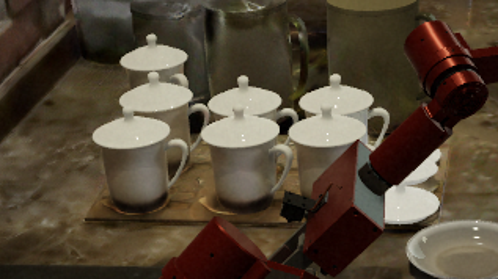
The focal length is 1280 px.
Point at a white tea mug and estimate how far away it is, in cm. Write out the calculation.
Location: (245, 173)
Endpoints: (213, 180), (287, 173)
Size in the image = √((287 − 213)² + (180 − 173)²) = 74 px
True size ≈ 9.3 cm
Depth = focal length × true size ÷ size in the image = 1280 × 9.3 ÷ 74 = 160.9 cm
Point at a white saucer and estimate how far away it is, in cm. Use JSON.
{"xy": [476, 257], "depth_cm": 149.3}
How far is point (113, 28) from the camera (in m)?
2.088
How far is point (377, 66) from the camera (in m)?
1.779
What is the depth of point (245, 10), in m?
1.770
